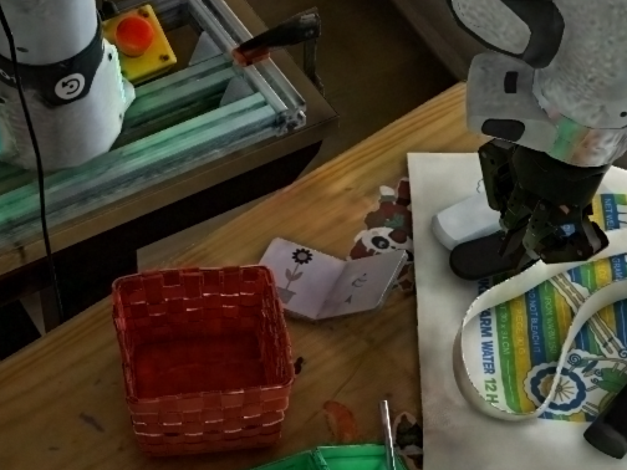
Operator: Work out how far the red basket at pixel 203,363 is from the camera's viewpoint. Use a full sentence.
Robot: The red basket at pixel 203,363 lies at roughly 1.46 meters from the camera.
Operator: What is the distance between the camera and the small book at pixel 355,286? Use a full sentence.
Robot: From the viewpoint of this photo, the small book at pixel 355,286 is 1.48 meters away.
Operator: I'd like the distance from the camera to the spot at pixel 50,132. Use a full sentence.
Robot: The estimated depth of the spot at pixel 50,132 from the camera is 1.77 meters.
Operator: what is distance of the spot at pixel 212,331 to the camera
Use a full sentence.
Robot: The scene depth at the spot at pixel 212,331 is 1.47 meters.
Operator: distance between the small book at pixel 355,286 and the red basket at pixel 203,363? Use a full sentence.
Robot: In the real scene, the small book at pixel 355,286 and the red basket at pixel 203,363 are separated by 0.15 meters, point to point.
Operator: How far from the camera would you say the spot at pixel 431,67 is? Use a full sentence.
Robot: The estimated depth of the spot at pixel 431,67 from the camera is 3.05 meters.
